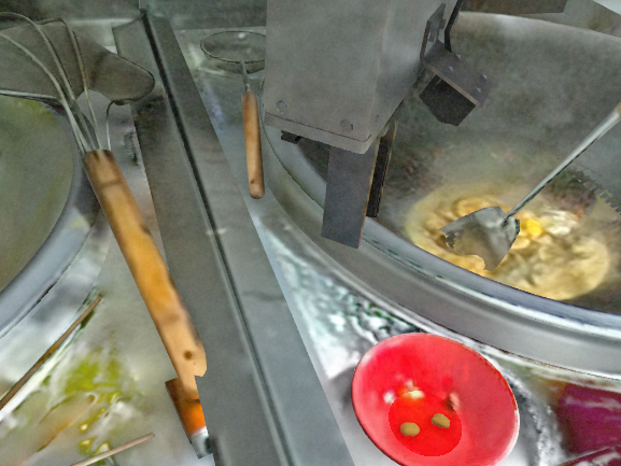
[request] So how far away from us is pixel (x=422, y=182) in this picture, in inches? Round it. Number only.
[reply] 44
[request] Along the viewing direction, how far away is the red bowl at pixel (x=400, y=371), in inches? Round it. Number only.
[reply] 22
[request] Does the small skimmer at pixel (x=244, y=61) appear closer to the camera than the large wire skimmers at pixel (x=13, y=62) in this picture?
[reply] Nope
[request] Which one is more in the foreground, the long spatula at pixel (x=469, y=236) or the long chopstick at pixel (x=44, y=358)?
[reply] long chopstick
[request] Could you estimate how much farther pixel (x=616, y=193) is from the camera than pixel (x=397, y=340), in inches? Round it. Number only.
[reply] 21
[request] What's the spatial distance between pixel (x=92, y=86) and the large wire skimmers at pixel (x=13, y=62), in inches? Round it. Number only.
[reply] 4
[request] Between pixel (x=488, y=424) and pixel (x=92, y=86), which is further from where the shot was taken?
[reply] pixel (x=92, y=86)
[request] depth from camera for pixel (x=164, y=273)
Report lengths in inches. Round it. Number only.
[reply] 22
